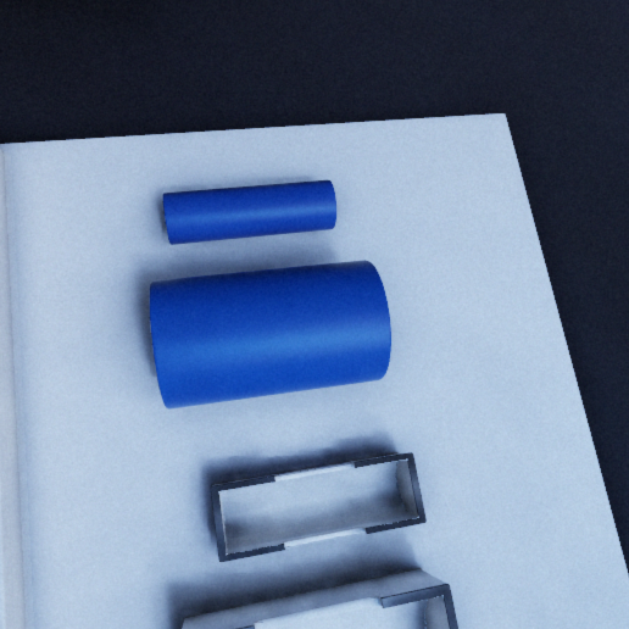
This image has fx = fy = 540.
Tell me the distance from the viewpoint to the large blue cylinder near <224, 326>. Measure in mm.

127 mm

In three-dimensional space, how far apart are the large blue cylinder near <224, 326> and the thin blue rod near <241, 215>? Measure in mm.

43 mm

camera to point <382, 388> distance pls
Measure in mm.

163 mm

